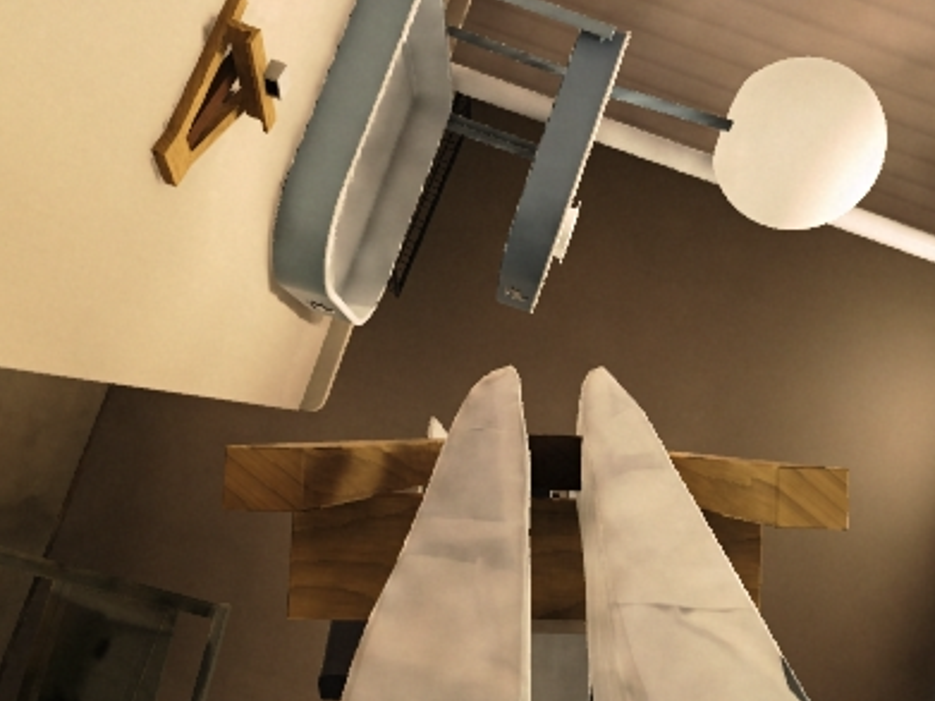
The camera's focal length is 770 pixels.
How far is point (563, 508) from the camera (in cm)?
13.4
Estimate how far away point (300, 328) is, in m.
0.93
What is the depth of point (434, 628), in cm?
7.6
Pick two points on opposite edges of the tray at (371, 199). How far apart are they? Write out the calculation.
Physical span: about 35.2 cm
Opposite edges: (337, 308), (447, 15)
Span in pixels = sqrt((447 - 337)^2 + (308 - 15)^2) = 313 px
